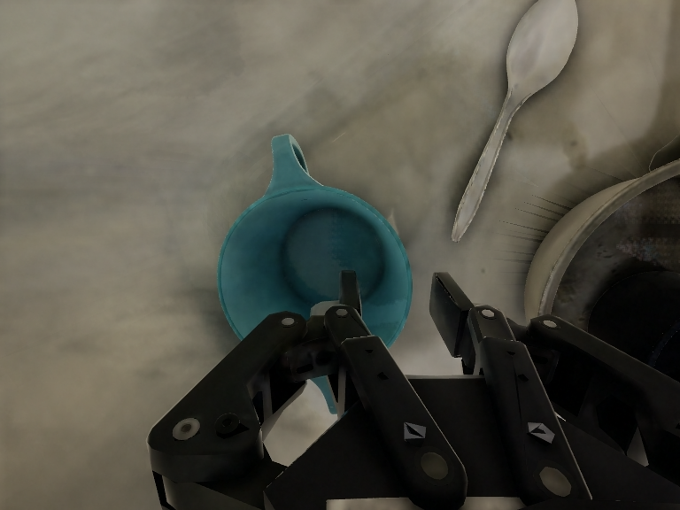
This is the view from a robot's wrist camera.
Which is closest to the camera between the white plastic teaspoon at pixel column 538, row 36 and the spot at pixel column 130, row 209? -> spot at pixel column 130, row 209
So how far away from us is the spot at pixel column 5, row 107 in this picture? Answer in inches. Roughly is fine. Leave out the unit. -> 4
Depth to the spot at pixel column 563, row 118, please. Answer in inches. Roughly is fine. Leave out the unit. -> 8
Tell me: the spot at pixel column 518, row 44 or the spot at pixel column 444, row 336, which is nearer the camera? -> spot at pixel column 444, row 336
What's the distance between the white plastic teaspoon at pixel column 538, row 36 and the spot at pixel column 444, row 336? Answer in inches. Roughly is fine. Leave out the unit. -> 6
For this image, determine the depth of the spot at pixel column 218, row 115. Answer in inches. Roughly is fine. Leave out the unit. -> 6
